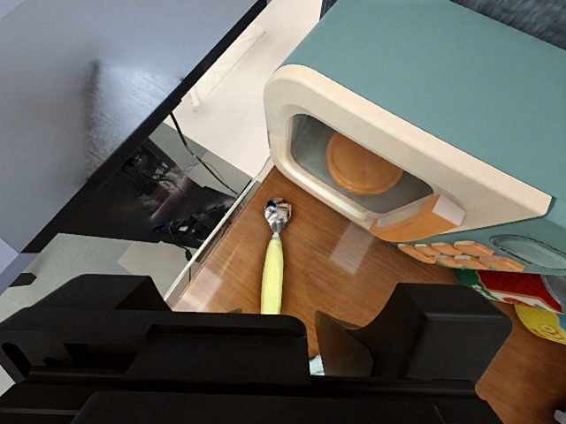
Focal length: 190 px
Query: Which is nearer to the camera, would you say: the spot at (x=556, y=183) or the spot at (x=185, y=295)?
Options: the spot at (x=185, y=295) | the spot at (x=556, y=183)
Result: the spot at (x=556, y=183)
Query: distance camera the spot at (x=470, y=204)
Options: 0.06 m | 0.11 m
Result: 0.11 m
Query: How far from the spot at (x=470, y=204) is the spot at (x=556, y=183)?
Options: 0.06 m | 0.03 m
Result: 0.03 m
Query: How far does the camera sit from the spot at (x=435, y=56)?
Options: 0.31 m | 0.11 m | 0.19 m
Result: 0.11 m
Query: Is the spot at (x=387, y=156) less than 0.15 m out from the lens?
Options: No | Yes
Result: Yes
